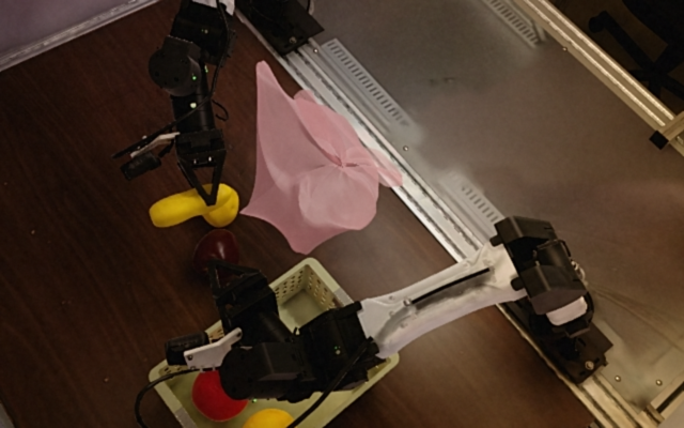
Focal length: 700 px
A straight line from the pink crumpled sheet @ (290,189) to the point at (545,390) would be 51.3 centimetres long.
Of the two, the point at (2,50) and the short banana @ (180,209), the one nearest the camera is the short banana @ (180,209).
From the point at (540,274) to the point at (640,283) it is 57.9 centimetres.
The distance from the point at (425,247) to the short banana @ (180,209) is 43.9 centimetres.
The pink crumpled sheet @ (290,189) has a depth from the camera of 109.2 centimetres.
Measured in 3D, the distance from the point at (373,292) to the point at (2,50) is 83.7 centimetres.
